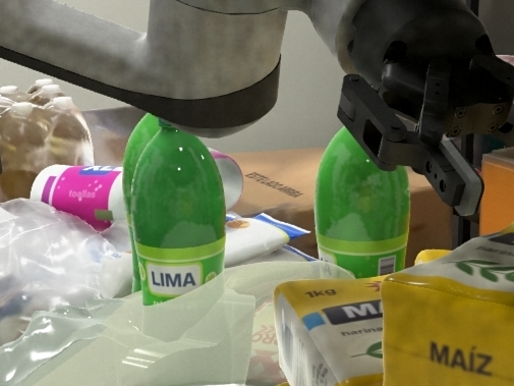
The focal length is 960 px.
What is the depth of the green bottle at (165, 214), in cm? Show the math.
Real span ≈ 9.9 cm
Endpoints: (131, 214), (225, 214)
Span in the image = 225 − 131 = 94 px
Depth = focal length × real span / span in the image = 960 × 9.9 / 94 = 101.1 cm
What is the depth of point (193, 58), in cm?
64.5
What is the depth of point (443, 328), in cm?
43.0
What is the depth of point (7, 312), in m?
1.242
